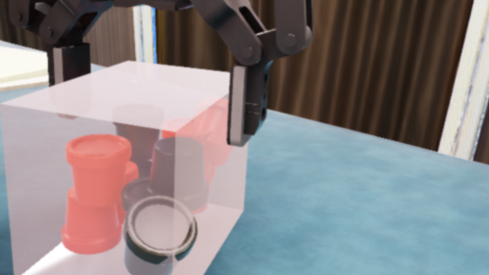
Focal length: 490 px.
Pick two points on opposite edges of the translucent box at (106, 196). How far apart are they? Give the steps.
Physical size ≈ 12.4 cm
Opposite edges: (7, 205), (244, 185)
Size in pixels = √((244 - 7)² + (205 - 185)²) = 238 px
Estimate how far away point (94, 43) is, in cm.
115.0
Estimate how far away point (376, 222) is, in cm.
29.4
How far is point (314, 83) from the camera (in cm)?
81.4
